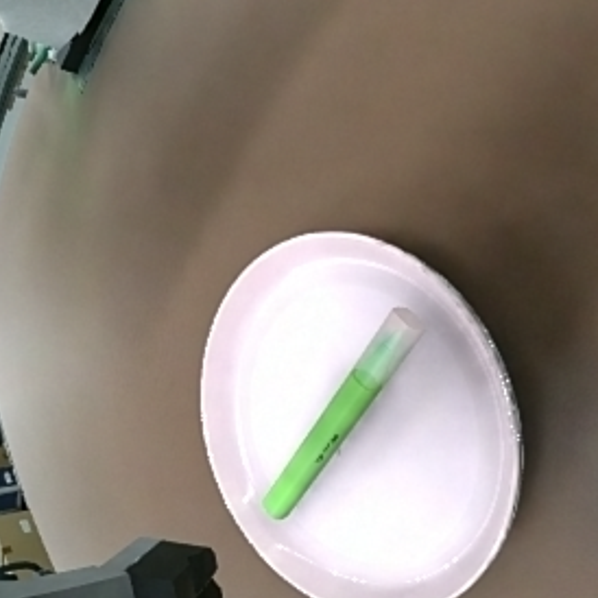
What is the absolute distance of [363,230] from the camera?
0.242 m

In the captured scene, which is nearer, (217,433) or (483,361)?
(483,361)

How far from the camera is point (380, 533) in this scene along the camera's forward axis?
22.0 cm

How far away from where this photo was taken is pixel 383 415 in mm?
218

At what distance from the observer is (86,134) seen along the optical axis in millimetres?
493

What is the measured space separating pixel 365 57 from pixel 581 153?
0.128 meters

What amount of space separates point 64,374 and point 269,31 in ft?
1.341

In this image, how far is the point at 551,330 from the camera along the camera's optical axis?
178 mm

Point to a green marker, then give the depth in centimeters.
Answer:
(304, 474), 23.4 centimeters

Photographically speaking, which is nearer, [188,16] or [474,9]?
[474,9]

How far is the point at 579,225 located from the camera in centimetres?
17.0

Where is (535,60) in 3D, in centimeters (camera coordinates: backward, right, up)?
(-18.1, 9.7, 10.4)

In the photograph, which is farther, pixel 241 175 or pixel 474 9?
pixel 241 175

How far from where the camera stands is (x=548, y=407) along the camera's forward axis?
0.583 ft

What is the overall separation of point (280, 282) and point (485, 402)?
0.398ft

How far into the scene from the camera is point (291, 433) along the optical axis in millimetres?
259

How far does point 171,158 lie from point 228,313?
159mm

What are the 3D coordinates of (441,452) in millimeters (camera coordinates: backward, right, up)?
(-197, 58, -65)
